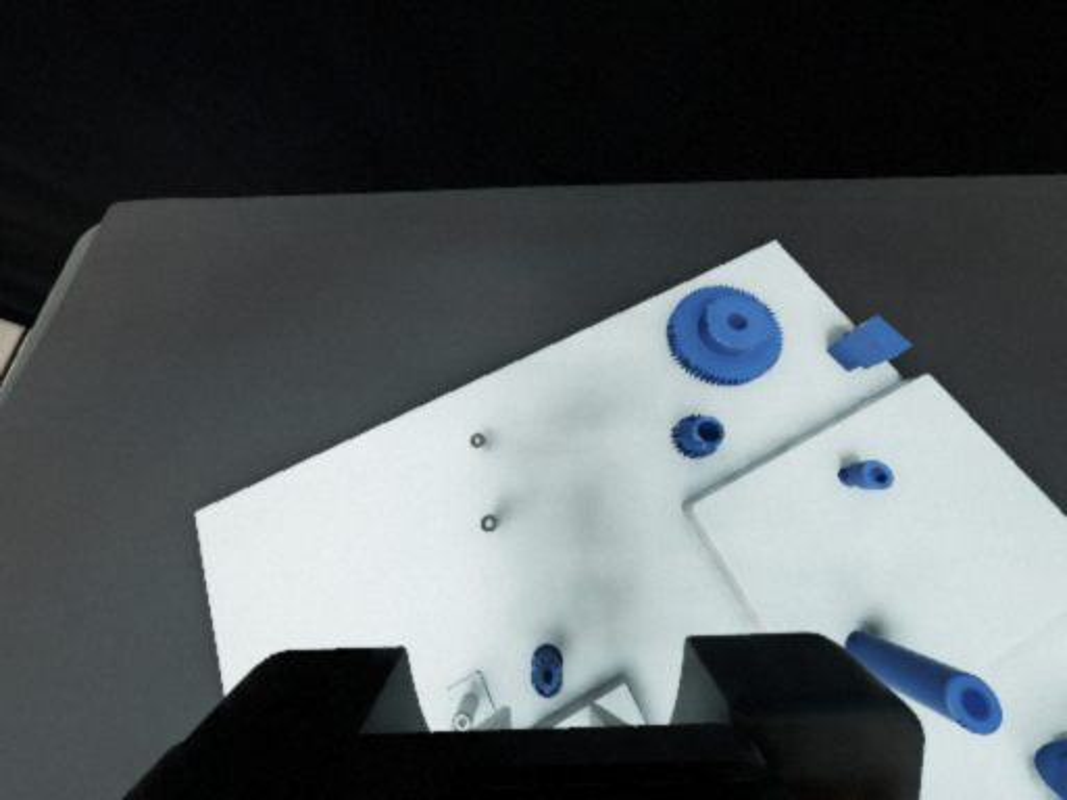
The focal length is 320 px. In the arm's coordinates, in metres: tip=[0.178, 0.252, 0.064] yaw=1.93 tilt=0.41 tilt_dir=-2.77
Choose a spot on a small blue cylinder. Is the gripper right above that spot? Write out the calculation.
Small blue cylinder: pixel (882, 478)
Spot straight below the gripper: (549, 697)
Offset right in the picture: about 0.151 m
Offset up in the picture: about 0.081 m
Picture right, in the arm's axes = (cos(yaw), sin(yaw)) = (cos(1.93), sin(1.93)) = (-0.352, 0.936)
Picture up, in the arm's axes = (-sin(yaw), cos(yaw)) = (-0.936, -0.352)
Move = offset right * picture right + offset up * picture up = 0.151 * (-0.352, 0.936) + 0.081 * (-0.936, -0.352) = (-0.129, 0.113) m
New position = tip + move = (0.178, 0.252) + (-0.129, 0.113) = (0.049, 0.365) m
Distance to move = sqrt((-0.129)^2 + 0.113^2) = 0.171 m
Lined up (within 0.02 m)? 0.171 >= 0.02, so no
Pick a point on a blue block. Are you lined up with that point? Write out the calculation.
Blue block: pixel (859, 342)
Spot straight below the gripper: (549, 697)
Offset right in the picture: about 0.171 m
Offset up in the picture: about 0.151 m
Picture right, in the arm's axes = (cos(yaw), sin(yaw)) = (cos(1.93), sin(1.93)) = (-0.352, 0.936)
Picture up, in the arm's axes = (-sin(yaw), cos(yaw)) = (-0.936, -0.352)
Move = offset right * picture right + offset up * picture up = 0.171 * (-0.352, 0.936) + 0.151 * (-0.936, -0.352) = (-0.202, 0.107) m
New position = tip + move = (0.178, 0.252) + (-0.202, 0.107) = (-0.024, 0.359) m
Distance to move = sqrt((-0.202)^2 + 0.107^2) = 0.229 m
Lined up (within 0.02 m)? 0.229 >= 0.02, so no
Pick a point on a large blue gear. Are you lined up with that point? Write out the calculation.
Large blue gear: pixel (699, 326)
Spot straight below the gripper: (549, 697)
Offset right in the picture: about 0.093 m
Offset up in the picture: about 0.169 m
Picture right, in the arm's axes = (cos(yaw), sin(yaw)) = (cos(1.93), sin(1.93)) = (-0.352, 0.936)
Picture up, in the arm's axes = (-sin(yaw), cos(yaw)) = (-0.936, -0.352)
Move = offset right * picture right + offset up * picture up = 0.093 * (-0.352, 0.936) + 0.169 * (-0.936, -0.352) = (-0.191, 0.028) m
New position = tip + move = (0.178, 0.252) + (-0.191, 0.028) = (-0.013, 0.280) m
Distance to move = sqrt((-0.191)^2 + 0.028^2) = 0.193 m
Lined up (within 0.02 m)? 0.193 >= 0.02, so no
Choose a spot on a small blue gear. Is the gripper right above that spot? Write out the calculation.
Small blue gear: pixel (686, 434)
Spot straight below the gripper: (549, 697)
Offset right in the picture: about 0.075 m
Offset up in the picture: about 0.106 m
Picture right, in the arm's axes = (cos(yaw), sin(yaw)) = (cos(1.93), sin(1.93)) = (-0.352, 0.936)
Picture up, in the arm's axes = (-sin(yaw), cos(yaw)) = (-0.936, -0.352)
Move = offset right * picture right + offset up * picture up = 0.075 * (-0.352, 0.936) + 0.106 * (-0.936, -0.352) = (-0.126, 0.033) m
New position = tip + move = (0.178, 0.252) + (-0.126, 0.033) = (0.052, 0.285) m
Distance to move = sqrt((-0.126)^2 + 0.033^2) = 0.130 m
Lined up (within 0.02 m)? 0.130 >= 0.02, so no
